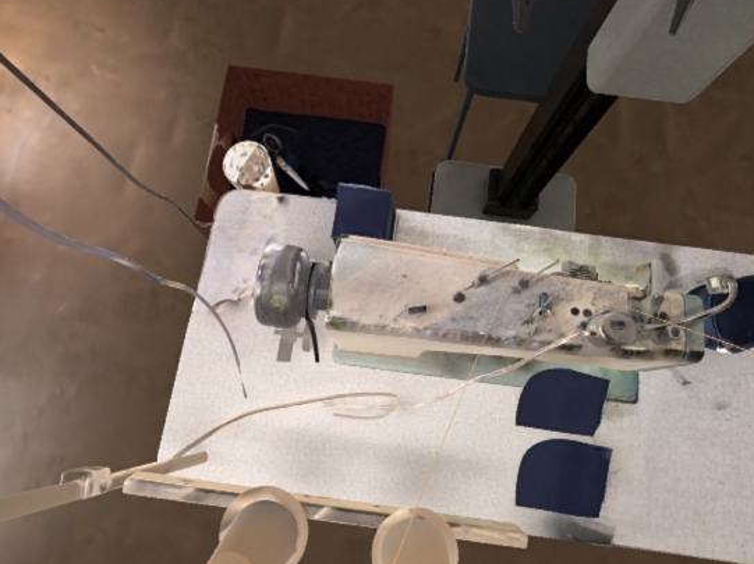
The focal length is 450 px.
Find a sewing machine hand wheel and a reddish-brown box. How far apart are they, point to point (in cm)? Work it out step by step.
Sewing machine hand wheel: pixel (280, 263), depth ≈ 55.6 cm
Reddish-brown box: pixel (328, 103), depth ≈ 104.7 cm
Difference across the image ≈ 40.4 cm
Depth difference = 104.7 - 55.6 = 49.1 cm
Total distance = √(difference across the image² + depth difference²) = √(40.4² + 49.1²) = 63.6 cm
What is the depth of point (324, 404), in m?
0.740
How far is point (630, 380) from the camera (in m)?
0.759
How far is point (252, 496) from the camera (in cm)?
45.1
